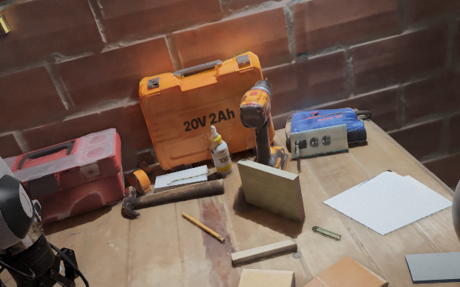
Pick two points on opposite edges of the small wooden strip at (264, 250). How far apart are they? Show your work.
Physical size ≈ 12.4 cm
Edge pixels: (232, 259), (295, 243)
Apparent size = √((295 - 232)² + (259 - 243)²) = 65 px
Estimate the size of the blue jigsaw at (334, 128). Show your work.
Physical size ≈ 20.0 cm
Edge pixels: (286, 136), (364, 124)
Apparent size = √((364 - 286)² + (136 - 124)²) = 79 px
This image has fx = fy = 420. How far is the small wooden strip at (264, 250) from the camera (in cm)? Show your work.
Distance = focal length · physical size / apparent size = 420 · 12.4 / 65 = 80.1 cm
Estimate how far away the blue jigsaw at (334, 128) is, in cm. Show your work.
Distance = focal length · physical size / apparent size = 420 · 20.0 / 79 = 106.3 cm
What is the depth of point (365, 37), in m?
1.154
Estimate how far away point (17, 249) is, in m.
0.673
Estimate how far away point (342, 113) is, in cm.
112.2
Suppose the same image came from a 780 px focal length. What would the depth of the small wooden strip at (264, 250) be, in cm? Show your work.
Distance = focal length · physical size / apparent size = 780 · 12.4 / 65 = 148.8 cm
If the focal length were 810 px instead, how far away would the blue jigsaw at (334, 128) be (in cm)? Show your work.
Distance = focal length · physical size / apparent size = 810 · 20.0 / 79 = 205.1 cm
